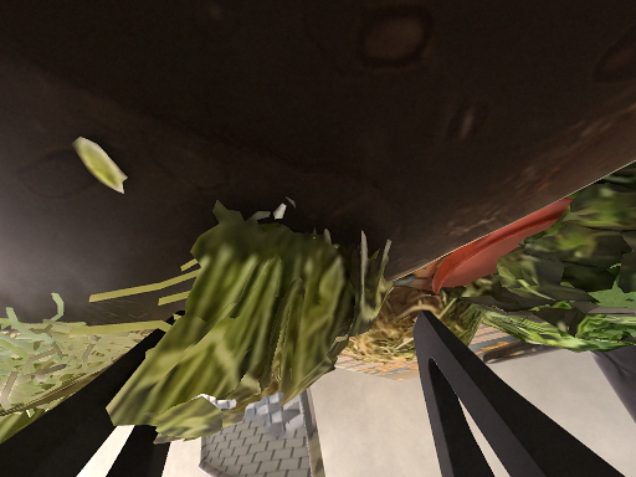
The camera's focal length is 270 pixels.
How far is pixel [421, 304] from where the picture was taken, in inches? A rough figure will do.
8in
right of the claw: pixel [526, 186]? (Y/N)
Y
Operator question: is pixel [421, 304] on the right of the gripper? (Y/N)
Y
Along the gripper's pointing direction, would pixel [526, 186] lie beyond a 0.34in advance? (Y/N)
Y
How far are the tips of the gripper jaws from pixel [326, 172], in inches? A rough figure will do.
2in
